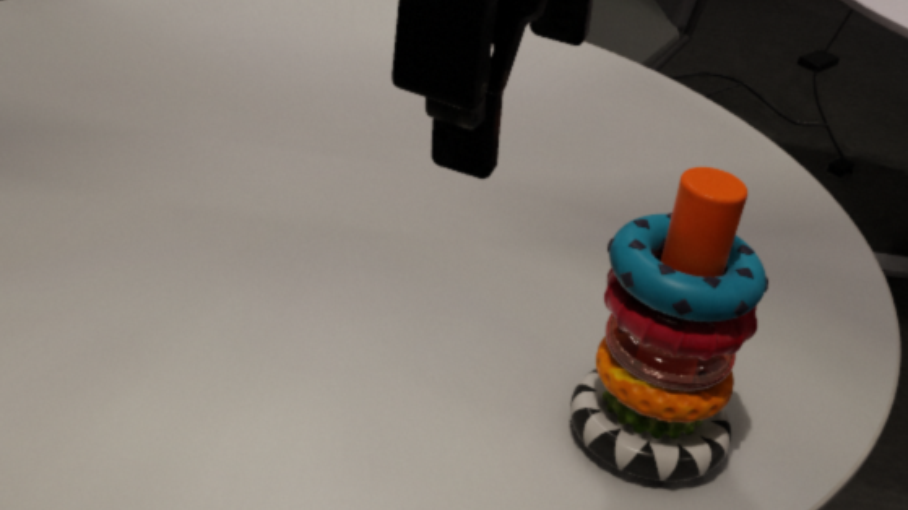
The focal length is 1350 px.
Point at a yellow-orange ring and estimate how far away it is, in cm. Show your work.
Location: (618, 385)
Edge pixels: (596, 368), (727, 403)
Apparent size = √((727 − 596)² + (403 − 368)²) = 136 px
Physical size ≈ 8.3 cm
Depth = focal length × physical size ÷ apparent size = 1350 × 8.3 ÷ 136 = 82.4 cm
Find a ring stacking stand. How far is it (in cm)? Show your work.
Location: (596, 419)
Edge pixels: (570, 408), (726, 456)
Apparent size = √((726 − 570)² + (456 − 408)²) = 163 px
Physical size ≈ 10.2 cm
Depth = focal length × physical size ÷ apparent size = 1350 × 10.2 ÷ 163 = 84.5 cm
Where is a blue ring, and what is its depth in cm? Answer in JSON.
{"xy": [671, 286], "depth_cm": 78.4}
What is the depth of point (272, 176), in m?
1.103
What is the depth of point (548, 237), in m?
1.087
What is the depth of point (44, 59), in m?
1.223
